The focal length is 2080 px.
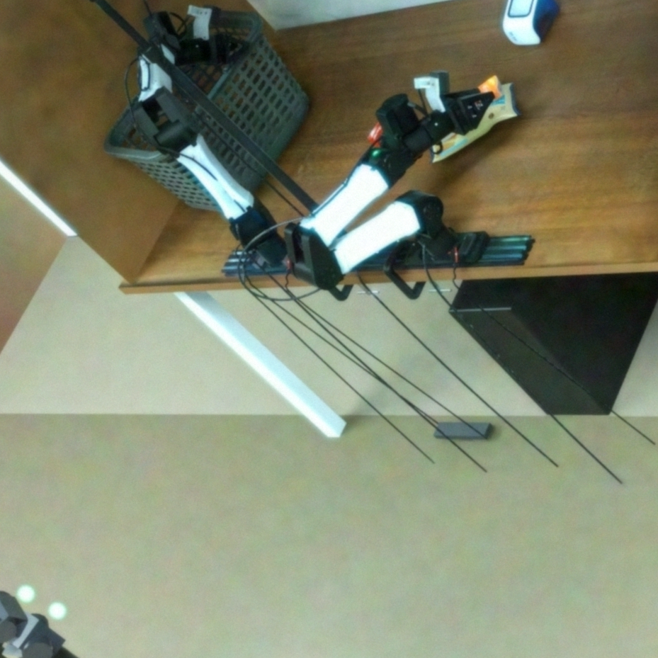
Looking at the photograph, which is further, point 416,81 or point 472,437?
point 472,437

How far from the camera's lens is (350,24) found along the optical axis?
5.063 meters

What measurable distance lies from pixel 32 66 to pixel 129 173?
1.201ft

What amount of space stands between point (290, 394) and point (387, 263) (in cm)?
104.7

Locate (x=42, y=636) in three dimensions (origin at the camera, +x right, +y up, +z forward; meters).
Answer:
(-0.552, -0.592, 4.005)

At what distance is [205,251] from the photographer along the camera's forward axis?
190.50 inches

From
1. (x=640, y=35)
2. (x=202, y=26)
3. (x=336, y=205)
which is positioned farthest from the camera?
(x=202, y=26)

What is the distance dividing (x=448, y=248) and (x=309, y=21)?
1223 mm

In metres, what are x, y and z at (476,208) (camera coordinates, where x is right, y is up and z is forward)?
(0.303, 0.248, 4.270)

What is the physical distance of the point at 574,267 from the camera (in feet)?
12.992

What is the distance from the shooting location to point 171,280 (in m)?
4.855

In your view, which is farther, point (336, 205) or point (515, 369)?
point (515, 369)

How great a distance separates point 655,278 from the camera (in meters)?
4.898

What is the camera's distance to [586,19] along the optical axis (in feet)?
14.568

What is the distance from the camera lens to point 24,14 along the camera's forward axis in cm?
473.6

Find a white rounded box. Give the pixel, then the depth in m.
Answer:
[537,3], 4.466 m

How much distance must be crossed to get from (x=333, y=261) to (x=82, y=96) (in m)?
1.118

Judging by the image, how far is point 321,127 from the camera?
4.852 metres
